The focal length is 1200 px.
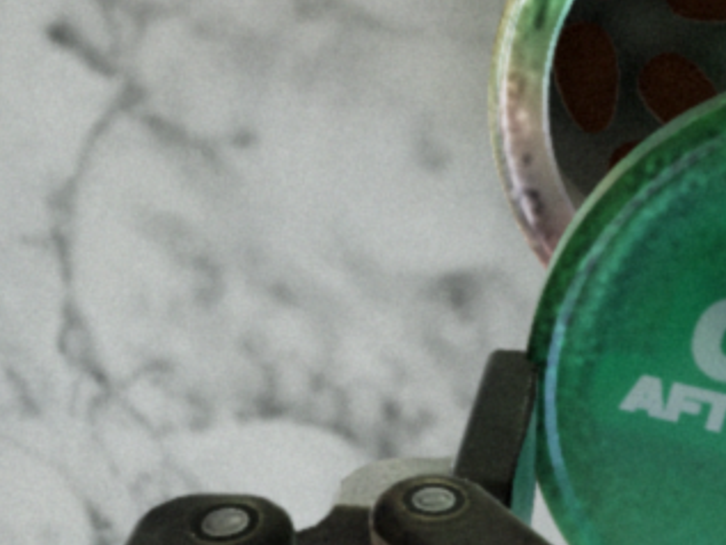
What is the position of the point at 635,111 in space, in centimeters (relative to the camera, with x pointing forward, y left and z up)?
(23.4, -5.5, 3.3)

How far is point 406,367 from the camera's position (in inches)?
10.48

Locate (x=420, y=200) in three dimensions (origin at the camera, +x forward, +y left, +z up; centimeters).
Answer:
(25.2, -1.3, 1.5)

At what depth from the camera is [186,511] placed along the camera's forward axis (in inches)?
4.55

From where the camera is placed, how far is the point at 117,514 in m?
0.29

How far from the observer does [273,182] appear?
25.7 centimetres

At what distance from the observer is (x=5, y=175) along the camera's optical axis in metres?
0.27

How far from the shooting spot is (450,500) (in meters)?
0.11

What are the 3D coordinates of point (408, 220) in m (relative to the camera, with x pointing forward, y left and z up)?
(0.254, -0.011, 0.011)

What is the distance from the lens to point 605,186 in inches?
5.65

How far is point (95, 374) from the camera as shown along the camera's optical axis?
281 mm

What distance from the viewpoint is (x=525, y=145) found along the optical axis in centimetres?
18.4
